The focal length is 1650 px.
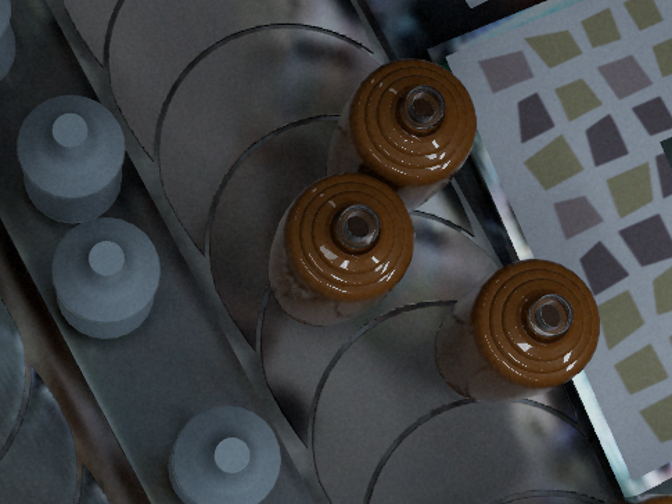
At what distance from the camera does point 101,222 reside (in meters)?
1.072

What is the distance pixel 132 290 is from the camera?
1058 mm

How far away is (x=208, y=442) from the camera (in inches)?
41.04

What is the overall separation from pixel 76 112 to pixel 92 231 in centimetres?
7.8

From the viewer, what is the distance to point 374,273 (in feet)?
3.368

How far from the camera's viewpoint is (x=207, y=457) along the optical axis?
1.039 meters

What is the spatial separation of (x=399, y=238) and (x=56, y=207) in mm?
258

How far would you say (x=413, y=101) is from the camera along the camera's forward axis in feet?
3.403

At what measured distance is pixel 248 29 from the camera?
1.218 metres

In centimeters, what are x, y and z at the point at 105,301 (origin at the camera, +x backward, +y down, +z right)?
(-105.4, 3.1, -14.7)

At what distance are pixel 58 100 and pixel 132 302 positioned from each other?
14.2cm

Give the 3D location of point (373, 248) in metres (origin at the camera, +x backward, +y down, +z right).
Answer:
(-1.021, -0.002, 0.023)

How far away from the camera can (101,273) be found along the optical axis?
1029 mm

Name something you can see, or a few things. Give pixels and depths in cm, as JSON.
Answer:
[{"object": "white bottle", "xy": [103, 298], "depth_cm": 105.2}]
